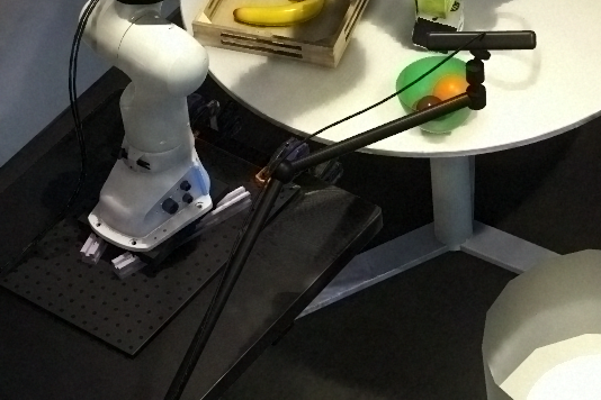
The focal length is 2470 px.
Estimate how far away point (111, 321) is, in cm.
409.2
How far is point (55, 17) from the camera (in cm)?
547.1
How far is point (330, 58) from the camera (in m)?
4.568
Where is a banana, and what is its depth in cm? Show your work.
Location: (302, 8)
Endpoints: (244, 21), (323, 2)
Apparent size = √((323 − 244)² + (21 − 2)²) = 81 px
Physical size ≈ 15.5 cm
Depth = focal length × physical size ÷ apparent size = 2470 × 15.5 ÷ 81 = 472.7 cm
